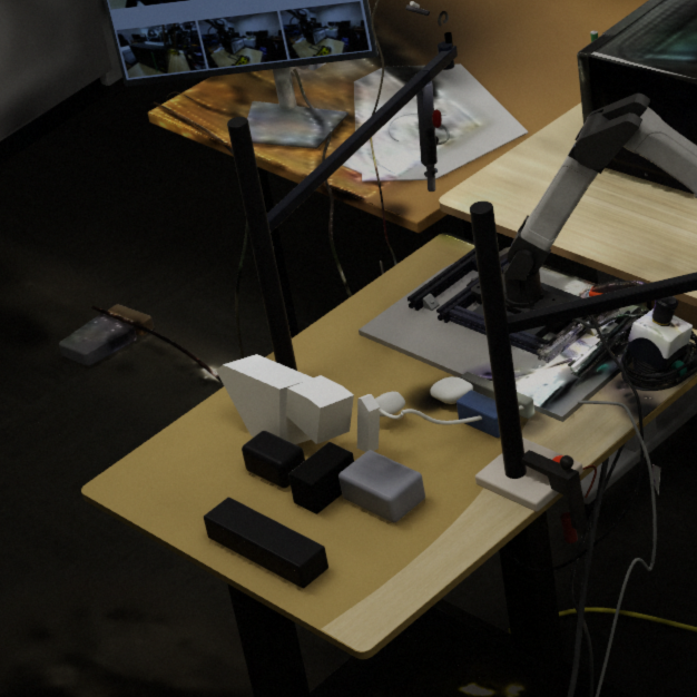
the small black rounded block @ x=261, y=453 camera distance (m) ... 3.49
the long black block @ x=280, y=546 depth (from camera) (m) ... 3.30
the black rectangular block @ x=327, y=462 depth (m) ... 3.43
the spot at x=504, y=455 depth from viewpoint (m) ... 3.37
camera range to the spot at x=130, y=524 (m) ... 3.49
